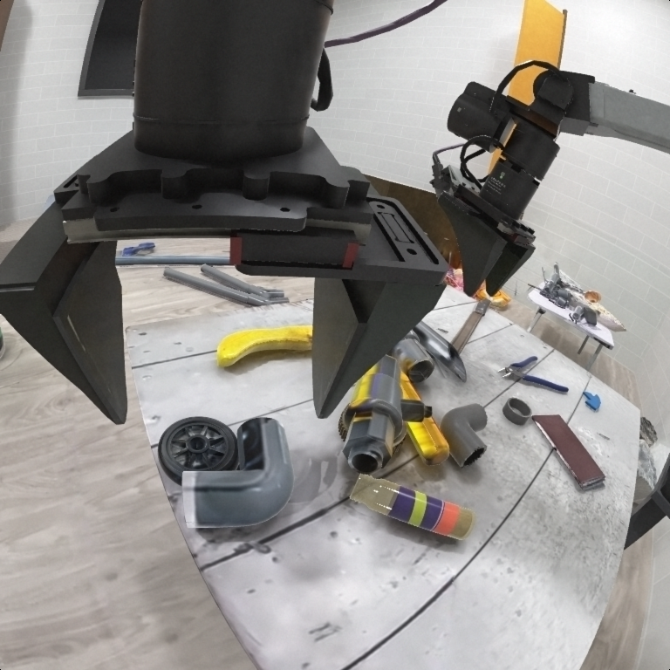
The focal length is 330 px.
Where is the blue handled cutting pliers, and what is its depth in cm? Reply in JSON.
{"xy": [526, 362], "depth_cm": 42.2}
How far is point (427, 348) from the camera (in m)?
0.395
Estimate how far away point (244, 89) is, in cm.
6.1
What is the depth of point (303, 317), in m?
0.417
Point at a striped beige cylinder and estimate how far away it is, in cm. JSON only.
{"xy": [389, 498], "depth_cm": 18.9}
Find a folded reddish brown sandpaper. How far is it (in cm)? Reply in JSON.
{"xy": [570, 443], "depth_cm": 28.2}
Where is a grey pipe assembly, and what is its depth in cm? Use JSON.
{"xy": [379, 420], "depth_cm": 20.5}
